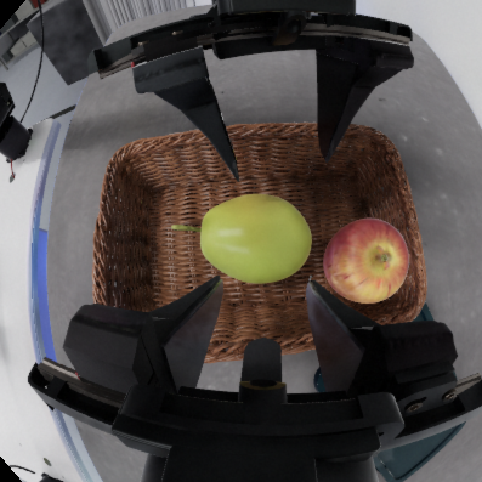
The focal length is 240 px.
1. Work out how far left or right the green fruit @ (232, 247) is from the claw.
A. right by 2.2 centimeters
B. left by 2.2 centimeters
B. left by 2.2 centimeters
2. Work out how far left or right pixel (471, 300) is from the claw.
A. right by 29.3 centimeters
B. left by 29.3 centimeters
A. right by 29.3 centimeters
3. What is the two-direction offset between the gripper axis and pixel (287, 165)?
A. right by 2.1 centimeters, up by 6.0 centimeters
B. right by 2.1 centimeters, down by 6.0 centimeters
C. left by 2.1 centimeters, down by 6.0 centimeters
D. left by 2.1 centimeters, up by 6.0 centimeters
A. right by 2.1 centimeters, up by 6.0 centimeters
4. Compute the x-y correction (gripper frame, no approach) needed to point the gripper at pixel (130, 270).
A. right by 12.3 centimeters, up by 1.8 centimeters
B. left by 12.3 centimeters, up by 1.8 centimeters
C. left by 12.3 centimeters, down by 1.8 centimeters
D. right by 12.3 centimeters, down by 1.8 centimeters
C. left by 12.3 centimeters, down by 1.8 centimeters
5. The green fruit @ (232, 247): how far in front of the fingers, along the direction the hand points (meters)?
0.029 meters.
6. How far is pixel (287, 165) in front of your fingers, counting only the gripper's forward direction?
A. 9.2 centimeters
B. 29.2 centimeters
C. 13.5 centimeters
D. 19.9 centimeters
C. 13.5 centimeters
